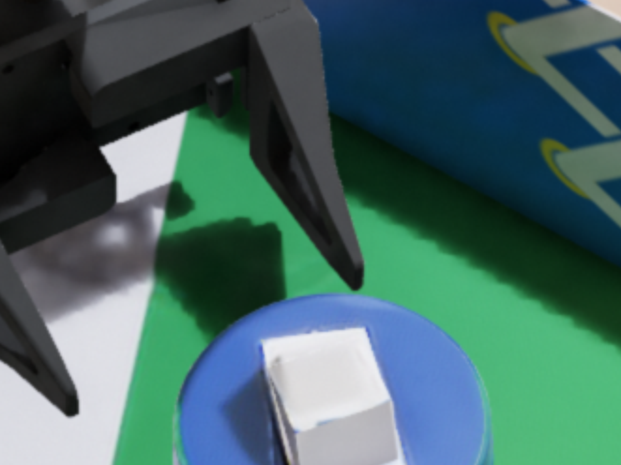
The range from the camera to point x=560, y=74 is 109.7 cm.
The camera depth at point x=528, y=147 is 113.4 cm.
From the viewpoint of this photo, point x=293, y=237 is 116.0 cm away.
The photo places point x=428, y=263 at a depth of 115.3 cm.
Straight-line distance, point x=321, y=175 to point x=428, y=263: 9.7 cm.
Relative to the camera, point x=321, y=175 sits at a depth of 106.6 cm.
The distance between the lens and point x=393, y=60 is 114.7 cm.
